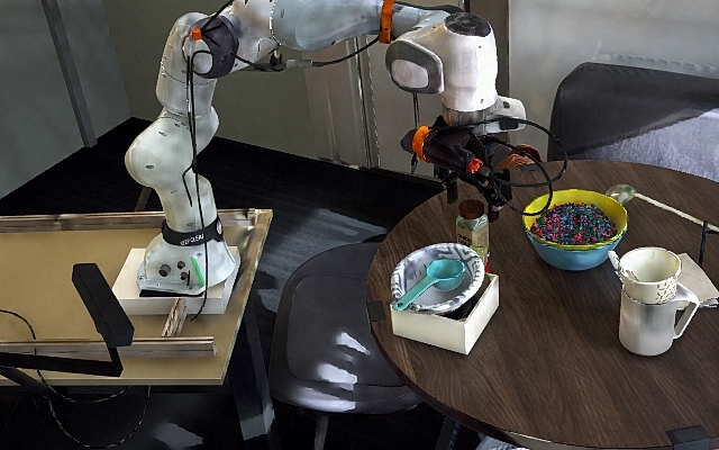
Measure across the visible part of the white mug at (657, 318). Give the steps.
True span ≈ 10.6 cm
Opposite edges: (620, 318), (690, 318)
Apparent span = 690 - 620 = 70 px
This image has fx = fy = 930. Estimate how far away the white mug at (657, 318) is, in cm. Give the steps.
Depth = focal length * true span / apparent span = 930 * 10.6 / 70 = 140.8 cm
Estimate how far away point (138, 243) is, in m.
2.32
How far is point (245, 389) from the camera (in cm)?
226.1
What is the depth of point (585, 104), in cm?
285.4
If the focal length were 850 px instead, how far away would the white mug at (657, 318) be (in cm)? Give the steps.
Depth = focal length * true span / apparent span = 850 * 10.6 / 70 = 128.7 cm
